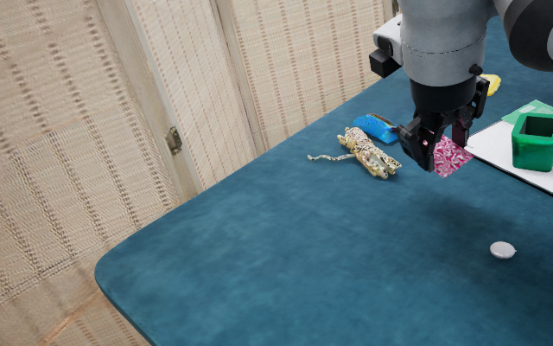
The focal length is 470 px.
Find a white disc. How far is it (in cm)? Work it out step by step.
Location: (504, 253)
Edges: (495, 242), (510, 257)
Span in pixels = √((510 - 495)² + (257 - 242)²) = 21 px
Actual span ≈ 2.7 cm
Depth = focal length · actual span / span in pixels = 470 · 2.7 / 21 = 60.4 cm
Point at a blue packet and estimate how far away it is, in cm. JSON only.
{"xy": [371, 122], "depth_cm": 93.8}
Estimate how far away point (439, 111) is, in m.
0.551
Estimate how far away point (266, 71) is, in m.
1.310
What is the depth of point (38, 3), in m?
0.704
